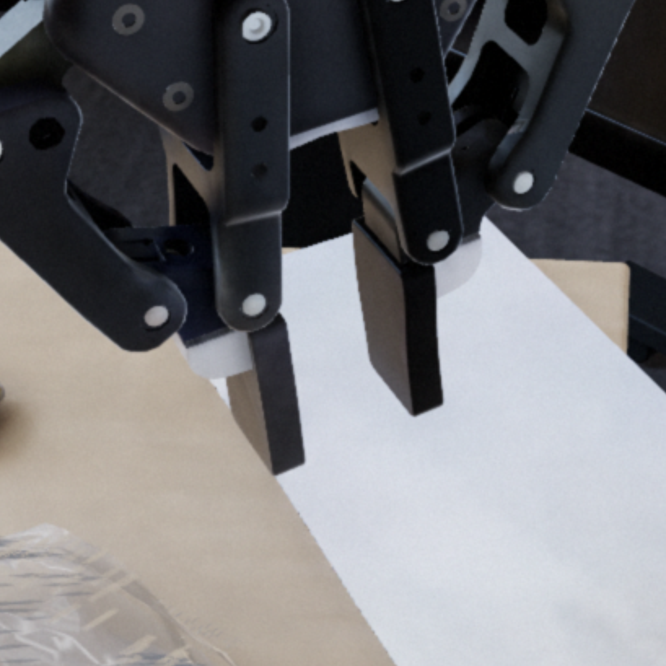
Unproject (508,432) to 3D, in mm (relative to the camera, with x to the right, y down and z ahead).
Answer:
(41, 23, 394)

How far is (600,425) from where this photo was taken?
1.292ft

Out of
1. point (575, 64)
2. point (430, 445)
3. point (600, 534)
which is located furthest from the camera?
point (430, 445)

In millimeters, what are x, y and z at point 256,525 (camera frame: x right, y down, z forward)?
(-17, 43, 378)

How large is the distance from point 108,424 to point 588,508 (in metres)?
0.12

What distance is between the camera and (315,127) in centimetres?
28.7

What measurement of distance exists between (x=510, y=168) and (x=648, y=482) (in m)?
0.10

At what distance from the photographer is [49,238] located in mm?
274

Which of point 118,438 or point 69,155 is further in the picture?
point 118,438

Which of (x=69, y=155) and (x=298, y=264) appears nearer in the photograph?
(x=69, y=155)

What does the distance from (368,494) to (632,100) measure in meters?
0.22

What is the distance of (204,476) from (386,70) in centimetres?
14.0

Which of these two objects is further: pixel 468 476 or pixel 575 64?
pixel 468 476

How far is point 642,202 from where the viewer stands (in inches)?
69.39

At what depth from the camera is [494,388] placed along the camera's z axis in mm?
406

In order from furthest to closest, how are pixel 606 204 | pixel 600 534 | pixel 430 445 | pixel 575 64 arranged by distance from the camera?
1. pixel 606 204
2. pixel 430 445
3. pixel 600 534
4. pixel 575 64

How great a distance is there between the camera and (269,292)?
0.30 metres

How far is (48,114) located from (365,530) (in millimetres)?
144

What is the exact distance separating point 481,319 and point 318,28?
163mm

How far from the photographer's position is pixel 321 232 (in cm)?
79.1

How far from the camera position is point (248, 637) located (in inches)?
13.90

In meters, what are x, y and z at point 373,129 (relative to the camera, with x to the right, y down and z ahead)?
(0.007, -0.036, 0.298)

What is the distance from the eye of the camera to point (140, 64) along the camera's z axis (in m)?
0.26
